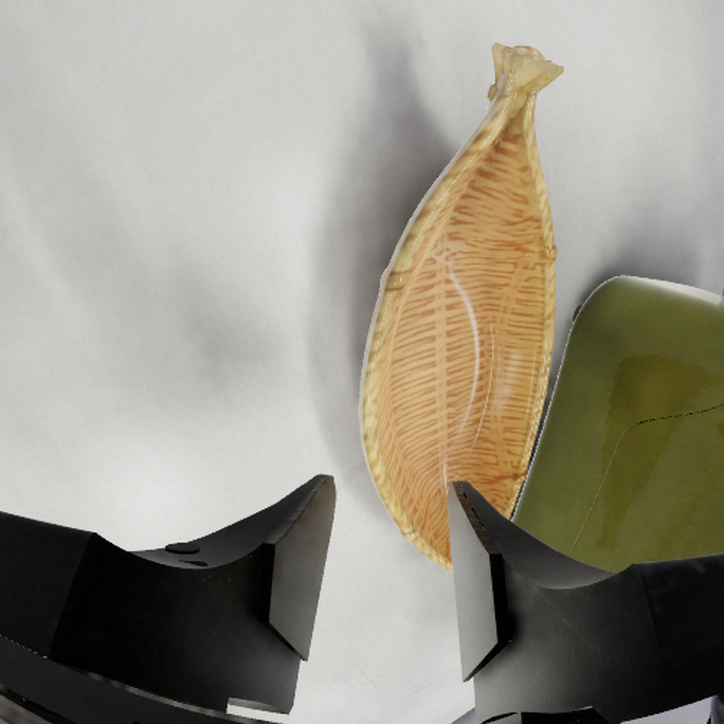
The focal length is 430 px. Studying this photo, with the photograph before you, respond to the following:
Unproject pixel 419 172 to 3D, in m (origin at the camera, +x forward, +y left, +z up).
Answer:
(0.170, -0.022, 0.081)

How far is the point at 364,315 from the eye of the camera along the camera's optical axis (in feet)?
0.61

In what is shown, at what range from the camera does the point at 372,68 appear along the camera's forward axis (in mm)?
143

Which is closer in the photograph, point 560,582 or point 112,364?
point 560,582

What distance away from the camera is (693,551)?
6.23 inches

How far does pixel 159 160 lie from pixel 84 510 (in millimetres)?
144

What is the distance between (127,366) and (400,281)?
0.10 meters

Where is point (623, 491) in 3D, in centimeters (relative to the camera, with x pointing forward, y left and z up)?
(20.7, -15.0, -7.1)

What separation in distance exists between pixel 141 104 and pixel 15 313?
8.2cm

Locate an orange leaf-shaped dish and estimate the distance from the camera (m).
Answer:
(468, 386), 0.224 m

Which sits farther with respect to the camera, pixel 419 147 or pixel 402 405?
pixel 402 405

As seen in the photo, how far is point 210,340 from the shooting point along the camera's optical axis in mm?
161

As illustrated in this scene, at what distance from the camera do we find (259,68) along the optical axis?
12.7 centimetres

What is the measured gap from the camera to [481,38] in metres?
0.15

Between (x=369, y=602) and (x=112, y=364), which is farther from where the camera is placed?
(x=369, y=602)

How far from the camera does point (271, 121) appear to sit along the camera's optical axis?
138mm

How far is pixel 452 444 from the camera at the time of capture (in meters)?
0.24

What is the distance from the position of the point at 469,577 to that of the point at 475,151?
12.6 cm
